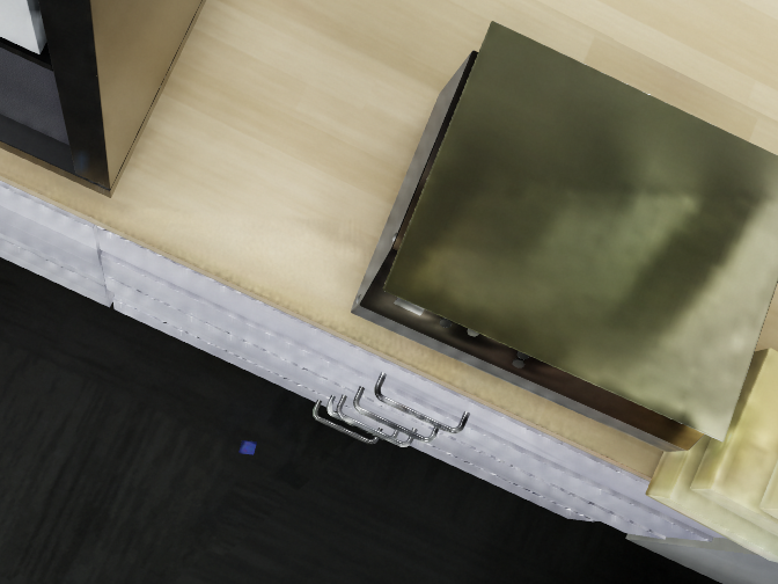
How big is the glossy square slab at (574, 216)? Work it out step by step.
Real span ≈ 33.7 cm
Edges: (436, 154), (769, 303)
Span in pixels = √((769 − 436)² + (303 − 154)²) = 365 px
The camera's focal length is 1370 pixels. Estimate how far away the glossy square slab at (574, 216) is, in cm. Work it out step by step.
Distance = focal length × real span / span in pixels = 1370 × 33.7 / 365 = 126.5 cm
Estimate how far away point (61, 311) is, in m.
2.152
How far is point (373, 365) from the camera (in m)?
1.461
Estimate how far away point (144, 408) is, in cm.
214.9
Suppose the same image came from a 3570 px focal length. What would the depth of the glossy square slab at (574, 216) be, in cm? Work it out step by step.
Distance = focal length × real span / span in pixels = 3570 × 33.7 / 365 = 329.6 cm
